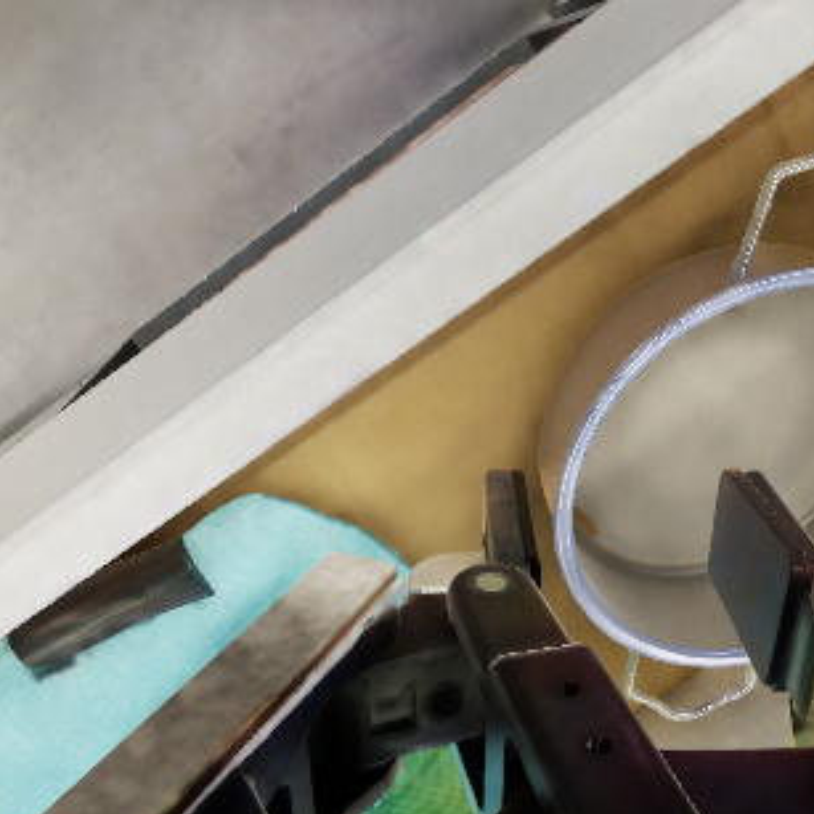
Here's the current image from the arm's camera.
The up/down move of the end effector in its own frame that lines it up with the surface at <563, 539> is 1.8 centimeters down.
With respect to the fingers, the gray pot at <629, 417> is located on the right.
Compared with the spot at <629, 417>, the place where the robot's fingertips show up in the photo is lower.
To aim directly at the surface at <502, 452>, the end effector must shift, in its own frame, down.
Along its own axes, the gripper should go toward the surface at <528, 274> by 1.3 centimeters to the left and 3.1 centimeters up.
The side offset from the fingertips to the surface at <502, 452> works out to 1.7 centimeters to the left.
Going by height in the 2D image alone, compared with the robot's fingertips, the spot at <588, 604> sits lower.
